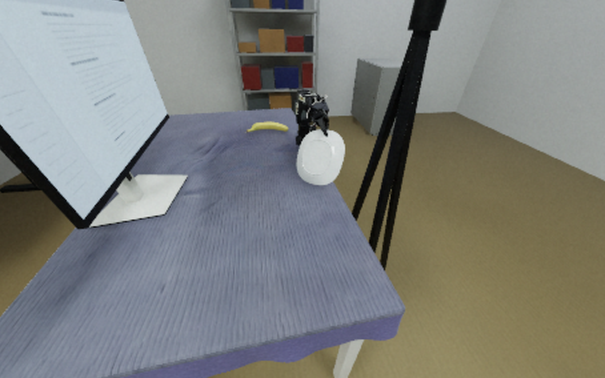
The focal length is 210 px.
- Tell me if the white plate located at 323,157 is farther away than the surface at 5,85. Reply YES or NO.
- YES
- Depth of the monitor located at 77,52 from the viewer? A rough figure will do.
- 18 inches
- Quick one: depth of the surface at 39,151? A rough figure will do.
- 14 inches
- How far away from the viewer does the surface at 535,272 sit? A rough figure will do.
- 50 inches
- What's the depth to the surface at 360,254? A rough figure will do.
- 22 inches
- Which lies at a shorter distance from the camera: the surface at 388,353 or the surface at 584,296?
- the surface at 388,353
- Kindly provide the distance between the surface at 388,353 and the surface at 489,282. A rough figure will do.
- 31 inches
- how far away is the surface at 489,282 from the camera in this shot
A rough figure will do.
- 49 inches
